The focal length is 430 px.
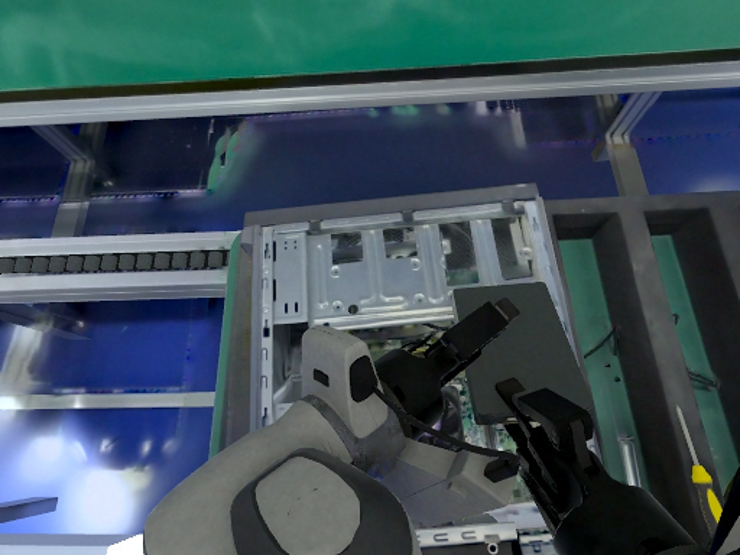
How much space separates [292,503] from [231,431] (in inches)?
16.45

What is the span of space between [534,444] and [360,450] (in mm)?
135

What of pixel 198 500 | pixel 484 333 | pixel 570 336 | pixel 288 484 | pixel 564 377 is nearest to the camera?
pixel 288 484

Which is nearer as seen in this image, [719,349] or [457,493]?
[457,493]

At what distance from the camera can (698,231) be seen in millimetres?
704

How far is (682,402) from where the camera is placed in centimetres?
58.8

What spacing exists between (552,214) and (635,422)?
0.349 metres

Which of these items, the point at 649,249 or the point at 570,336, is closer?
the point at 570,336

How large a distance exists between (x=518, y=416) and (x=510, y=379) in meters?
0.047

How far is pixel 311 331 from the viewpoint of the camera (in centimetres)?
34.0

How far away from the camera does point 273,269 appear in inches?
20.24

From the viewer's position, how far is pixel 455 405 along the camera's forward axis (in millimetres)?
519

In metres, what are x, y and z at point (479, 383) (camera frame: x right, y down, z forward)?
(0.102, 0.099, 0.401)

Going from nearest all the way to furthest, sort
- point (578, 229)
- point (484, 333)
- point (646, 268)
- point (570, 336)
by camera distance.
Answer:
1. point (484, 333)
2. point (570, 336)
3. point (646, 268)
4. point (578, 229)

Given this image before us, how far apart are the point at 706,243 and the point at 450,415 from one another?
0.523 meters

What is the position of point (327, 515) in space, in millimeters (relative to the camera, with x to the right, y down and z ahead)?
(-22, 123, 223)

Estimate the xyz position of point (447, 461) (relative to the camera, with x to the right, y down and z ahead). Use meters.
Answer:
(0.055, 0.131, 0.306)

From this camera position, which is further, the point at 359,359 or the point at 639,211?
the point at 639,211

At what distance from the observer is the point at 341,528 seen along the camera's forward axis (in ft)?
0.707

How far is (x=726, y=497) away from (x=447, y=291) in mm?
294

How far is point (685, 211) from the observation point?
0.691 metres

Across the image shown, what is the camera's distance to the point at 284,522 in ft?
0.727

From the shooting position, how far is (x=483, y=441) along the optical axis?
0.562 meters
